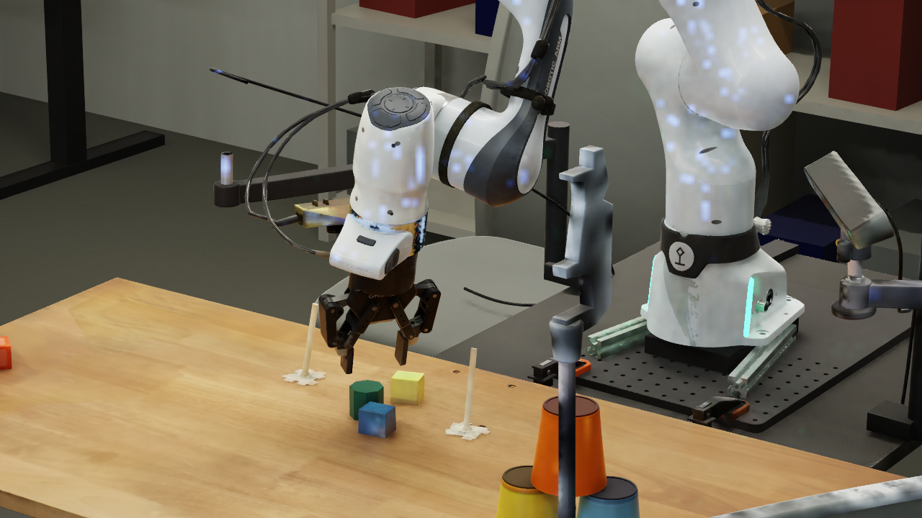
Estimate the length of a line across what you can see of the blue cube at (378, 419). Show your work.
Actual span ~ 4.5 cm
Endpoints: (358, 416), (396, 423)
Span in pixels = sqrt((396 - 358)**2 + (423 - 416)**2) = 39 px
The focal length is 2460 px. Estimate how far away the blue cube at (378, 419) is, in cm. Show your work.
Distance from the camera = focal length * actual span / span in pixels = 2460 * 4.5 / 39 = 283.8 cm
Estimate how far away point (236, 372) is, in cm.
300.9
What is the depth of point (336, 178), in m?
3.183
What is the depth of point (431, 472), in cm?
273.4
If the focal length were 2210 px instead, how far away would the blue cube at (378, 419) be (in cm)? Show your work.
Distance from the camera = focal length * actual span / span in pixels = 2210 * 4.5 / 39 = 255.0 cm
